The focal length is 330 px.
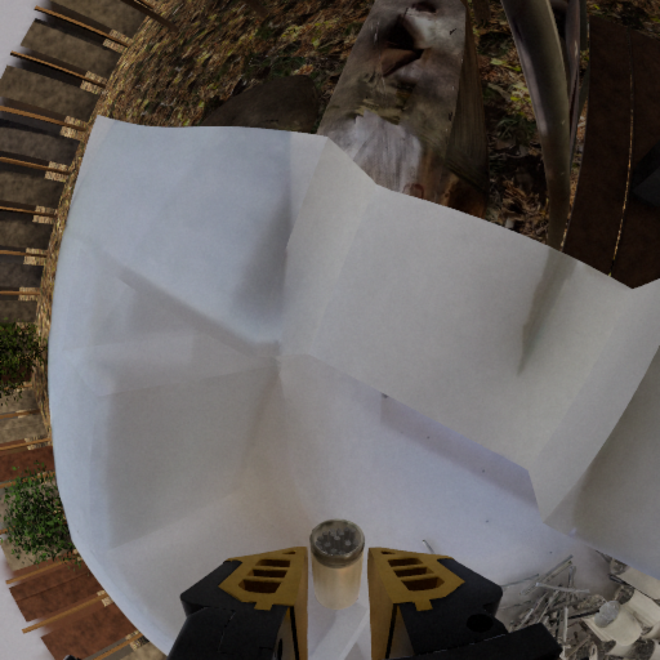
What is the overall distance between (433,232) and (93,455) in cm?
16.8

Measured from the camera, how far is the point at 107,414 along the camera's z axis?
12.2cm

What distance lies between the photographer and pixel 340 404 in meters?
0.203

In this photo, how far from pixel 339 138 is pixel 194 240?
17.58 inches

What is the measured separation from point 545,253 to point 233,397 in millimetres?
177

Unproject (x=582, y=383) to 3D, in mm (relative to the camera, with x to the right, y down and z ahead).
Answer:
(68, 14, 70)

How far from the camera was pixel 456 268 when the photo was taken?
85 millimetres

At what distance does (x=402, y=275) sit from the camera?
0.305ft

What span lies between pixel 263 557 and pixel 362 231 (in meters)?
0.111

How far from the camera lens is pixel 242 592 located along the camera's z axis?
61 millimetres

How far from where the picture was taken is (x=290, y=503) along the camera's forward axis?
22.7cm

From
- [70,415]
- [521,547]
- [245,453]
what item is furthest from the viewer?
[245,453]

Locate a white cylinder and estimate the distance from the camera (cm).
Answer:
(335,592), 10.2 cm

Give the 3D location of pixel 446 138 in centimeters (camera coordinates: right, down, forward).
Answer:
(16.5, -27.1, 39.5)

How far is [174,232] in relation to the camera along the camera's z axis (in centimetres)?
9.4

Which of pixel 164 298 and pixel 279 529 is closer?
pixel 164 298

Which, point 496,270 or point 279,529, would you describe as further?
point 279,529

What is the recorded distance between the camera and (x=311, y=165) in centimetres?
6.9
